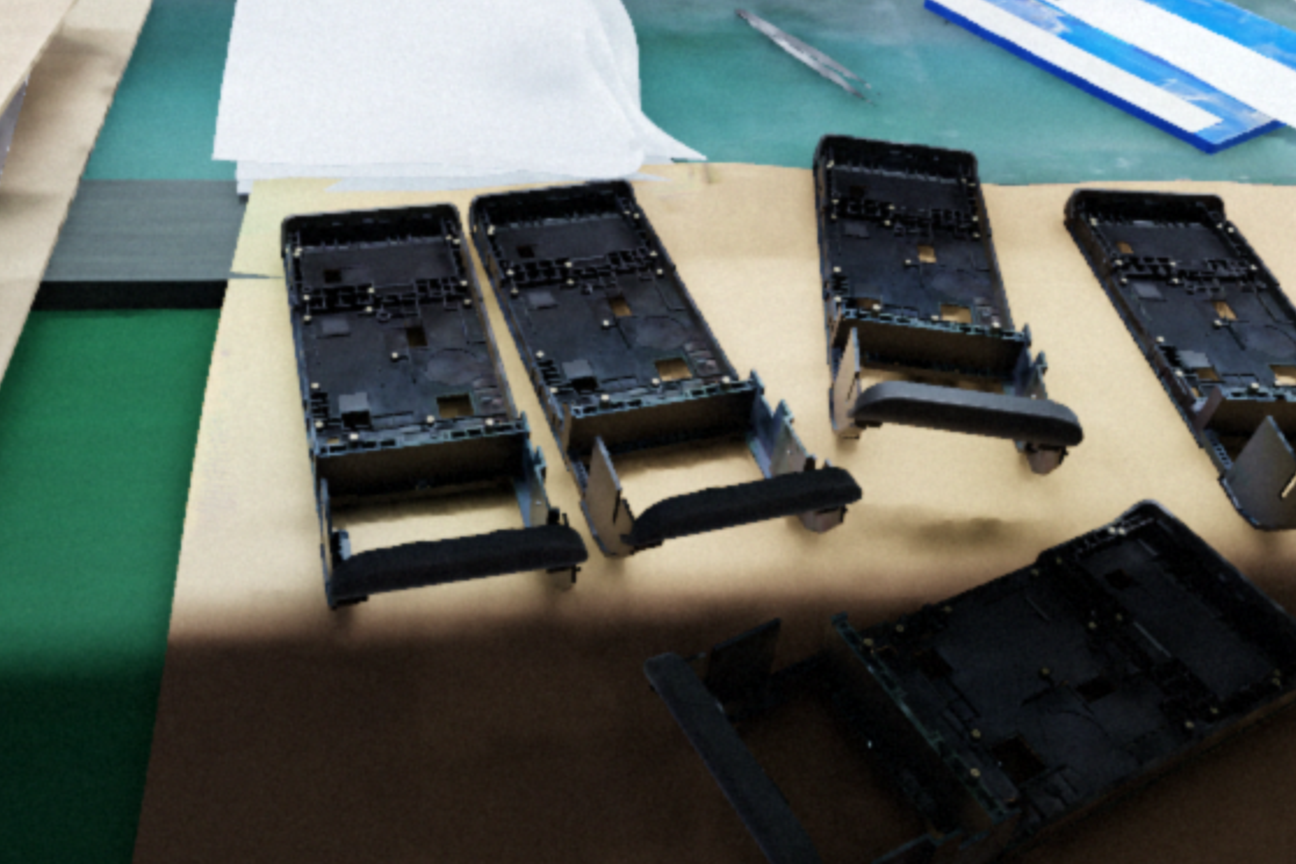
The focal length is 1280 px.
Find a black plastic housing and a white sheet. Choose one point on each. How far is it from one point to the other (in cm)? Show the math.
Black plastic housing: at (1060, 623), depth ~ 41.8 cm
White sheet: at (421, 49), depth ~ 66.7 cm
Gap across the image ~ 32.8 cm
Depth gap = 66.7 - 41.8 = 24.9 cm
Straight-line distance = sqrt(gap across the image**2 + depth gap**2) = sqrt(32.8**2 + 24.9**2) = 41.2 cm
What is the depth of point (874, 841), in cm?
36.0
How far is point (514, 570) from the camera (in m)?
0.378
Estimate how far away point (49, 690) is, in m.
0.387
